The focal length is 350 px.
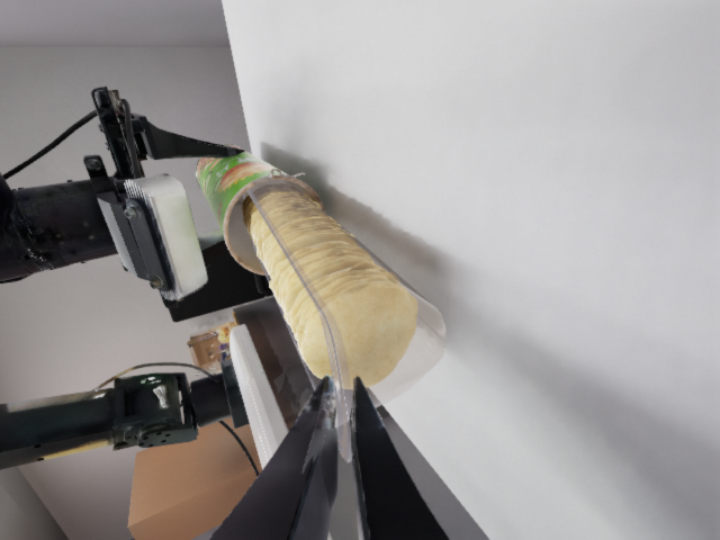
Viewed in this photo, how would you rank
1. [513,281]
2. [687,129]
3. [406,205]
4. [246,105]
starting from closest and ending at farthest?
1. [687,129]
2. [513,281]
3. [406,205]
4. [246,105]

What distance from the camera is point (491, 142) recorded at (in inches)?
4.20

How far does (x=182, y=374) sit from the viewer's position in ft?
1.548

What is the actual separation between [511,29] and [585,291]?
0.236 feet

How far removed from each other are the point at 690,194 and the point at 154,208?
22.0 cm

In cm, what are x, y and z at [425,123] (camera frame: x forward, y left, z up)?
(13.1, -2.5, 5.6)

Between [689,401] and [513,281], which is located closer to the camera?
[689,401]

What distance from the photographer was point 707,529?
79mm

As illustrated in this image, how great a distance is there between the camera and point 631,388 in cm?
8.7

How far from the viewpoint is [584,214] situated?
0.284 feet

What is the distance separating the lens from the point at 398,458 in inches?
2.96

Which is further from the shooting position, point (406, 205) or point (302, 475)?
point (406, 205)

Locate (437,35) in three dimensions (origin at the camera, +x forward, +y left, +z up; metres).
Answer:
(0.115, -0.026, 0.078)

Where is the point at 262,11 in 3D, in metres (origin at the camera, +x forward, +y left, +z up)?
(0.269, 0.076, 0.201)

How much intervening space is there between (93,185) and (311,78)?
0.167 m

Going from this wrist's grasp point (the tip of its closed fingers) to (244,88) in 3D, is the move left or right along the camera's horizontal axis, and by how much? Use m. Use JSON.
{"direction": "left", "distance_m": 0.126}

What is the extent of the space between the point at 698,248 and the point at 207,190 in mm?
303

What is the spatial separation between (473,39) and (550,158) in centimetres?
4.4

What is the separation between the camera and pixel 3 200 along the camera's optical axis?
0.690ft

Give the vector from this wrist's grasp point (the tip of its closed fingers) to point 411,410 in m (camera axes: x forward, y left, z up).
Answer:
(0.099, -0.035, -0.045)

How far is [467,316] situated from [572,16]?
97 mm

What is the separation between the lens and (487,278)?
12.2 cm

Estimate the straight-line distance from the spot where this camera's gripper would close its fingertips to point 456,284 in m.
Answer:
0.062

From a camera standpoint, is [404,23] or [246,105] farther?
[246,105]

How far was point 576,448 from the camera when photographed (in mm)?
106

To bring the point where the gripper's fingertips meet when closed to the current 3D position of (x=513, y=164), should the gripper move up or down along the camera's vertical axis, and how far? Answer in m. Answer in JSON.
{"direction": "up", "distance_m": 0.069}

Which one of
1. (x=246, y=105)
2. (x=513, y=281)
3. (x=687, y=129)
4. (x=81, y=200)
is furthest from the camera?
(x=246, y=105)
